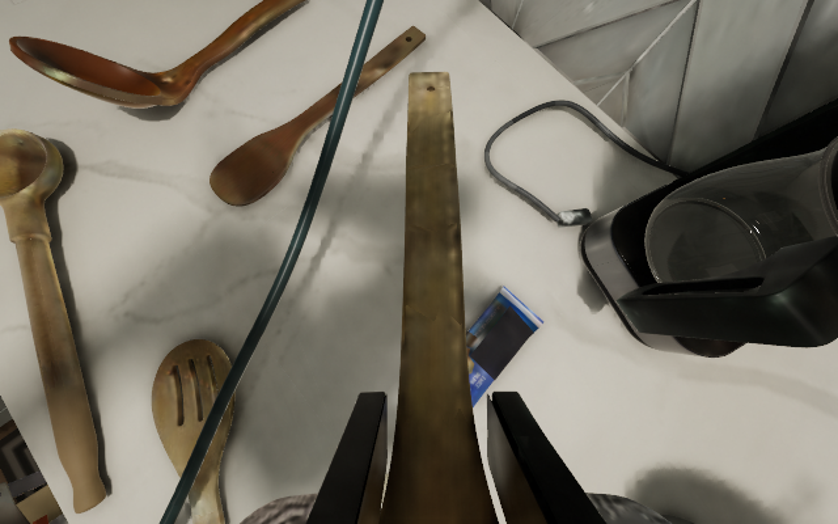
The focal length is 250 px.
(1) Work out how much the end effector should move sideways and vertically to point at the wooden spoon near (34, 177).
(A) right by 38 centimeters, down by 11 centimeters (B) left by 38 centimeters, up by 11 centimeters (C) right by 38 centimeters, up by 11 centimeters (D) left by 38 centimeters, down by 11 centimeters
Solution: (B) left by 38 centimeters, up by 11 centimeters
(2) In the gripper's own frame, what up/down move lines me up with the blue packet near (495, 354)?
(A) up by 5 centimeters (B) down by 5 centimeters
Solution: (B) down by 5 centimeters
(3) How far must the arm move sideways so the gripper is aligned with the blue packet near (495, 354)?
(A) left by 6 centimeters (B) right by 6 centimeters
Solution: (B) right by 6 centimeters
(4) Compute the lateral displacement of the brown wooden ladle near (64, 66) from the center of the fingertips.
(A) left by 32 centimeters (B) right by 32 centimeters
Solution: (A) left by 32 centimeters
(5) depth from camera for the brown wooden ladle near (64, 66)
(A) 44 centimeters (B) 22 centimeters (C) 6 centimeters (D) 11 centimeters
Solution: (B) 22 centimeters
